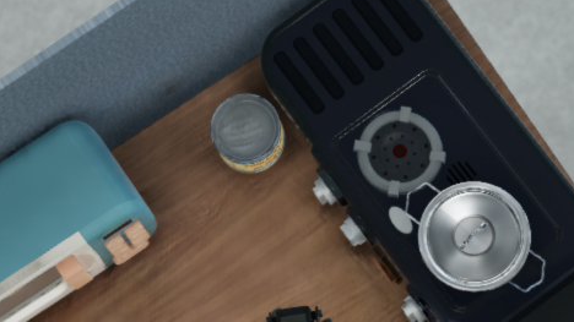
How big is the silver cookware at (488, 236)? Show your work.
Real size: about 10.1 cm
Endpoints: (418, 236), (529, 236)
Size in the image = 529 - 418 = 111 px
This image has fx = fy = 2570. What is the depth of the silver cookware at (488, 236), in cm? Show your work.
Distance = focal length * real size / size in the image = 2570 * 10.1 / 111 = 233.8 cm
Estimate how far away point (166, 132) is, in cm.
247.8
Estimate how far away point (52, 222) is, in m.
2.316
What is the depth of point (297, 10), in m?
2.514
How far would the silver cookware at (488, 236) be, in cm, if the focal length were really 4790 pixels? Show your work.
Distance = focal length * real size / size in the image = 4790 * 10.1 / 111 = 435.8 cm
